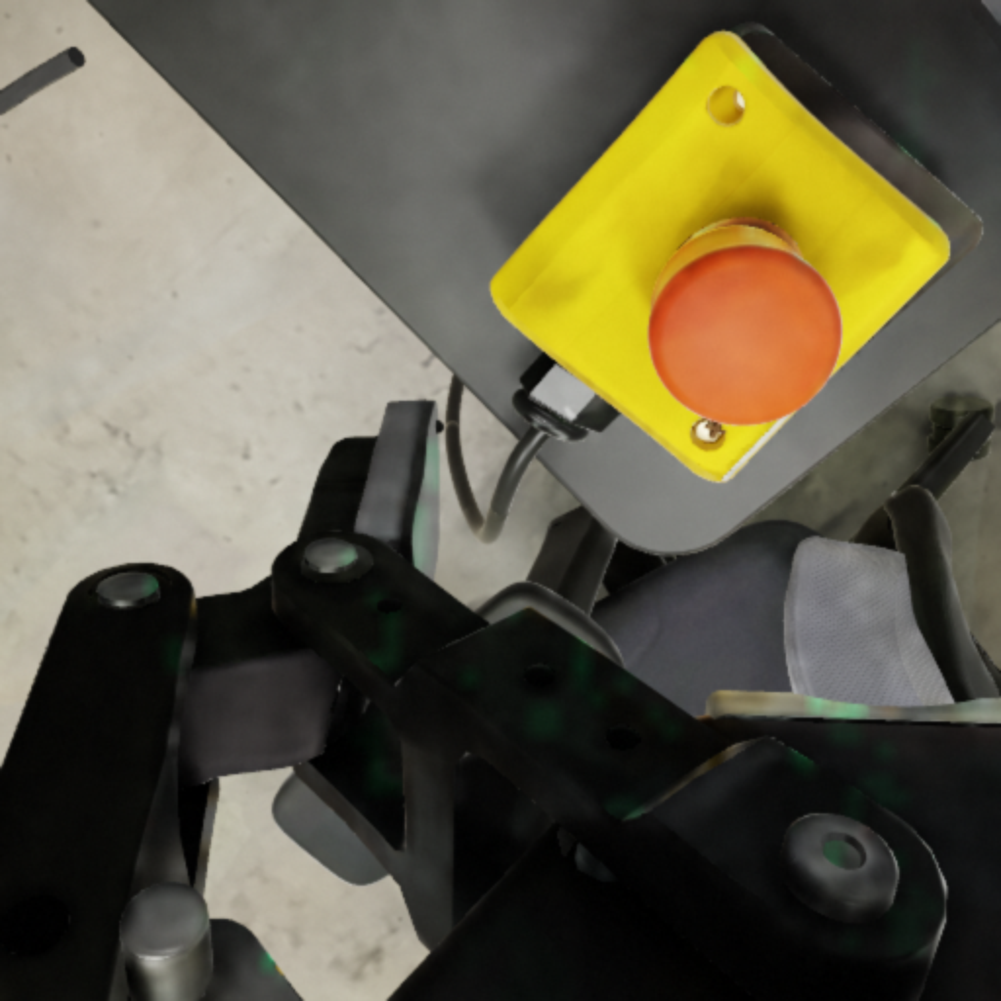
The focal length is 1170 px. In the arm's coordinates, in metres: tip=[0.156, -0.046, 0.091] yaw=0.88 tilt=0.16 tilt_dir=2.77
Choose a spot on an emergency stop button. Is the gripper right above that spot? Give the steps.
Emergency stop button: pixel (761, 309)
Going straight down, the gripper lands at: (699, 339)
Offset right in the picture: about 0.012 m
Offset up in the picture: about 0.006 m
Picture right, in the arm's axes = (cos(yaw), sin(yaw)) = (cos(0.88), sin(0.88)) = (0.637, 0.771)
Picture up, in the arm's axes = (-sin(yaw), cos(yaw)) = (-0.771, 0.637)
Move = offset right * picture right + offset up * picture up = 0.012 * (0.637, 0.771) + 0.006 * (-0.771, 0.637) = (0.003, 0.013) m
Goal = tip + move = (0.156, -0.046) + (0.003, 0.013) = (0.159, -0.033) m
Distance to move = sqrt(0.003^2 + 0.013^2) = 0.013 m
Lined up (within 0.02 m)? 0.013 < 0.02, so yes
